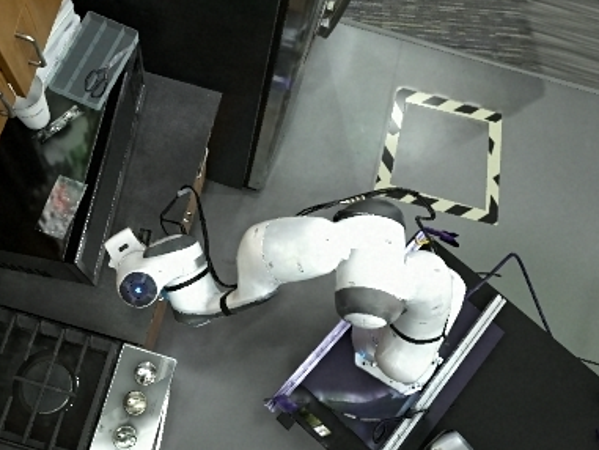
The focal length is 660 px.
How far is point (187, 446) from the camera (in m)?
2.307
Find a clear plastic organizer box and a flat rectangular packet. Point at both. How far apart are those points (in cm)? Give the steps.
Clear plastic organizer box: at (98, 36), depth ≈ 148.9 cm
Flat rectangular packet: at (66, 192), depth ≈ 137.6 cm
Difference across the image ≈ 34.9 cm
Depth difference = 148.9 - 137.6 = 11.3 cm
Straight-line distance = √(difference across the image² + depth difference²) = √(34.9² + 11.3²) = 36.7 cm
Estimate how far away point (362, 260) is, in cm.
105.7
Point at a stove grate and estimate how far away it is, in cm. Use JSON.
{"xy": [65, 335], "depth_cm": 150.4}
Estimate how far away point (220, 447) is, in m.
2.312
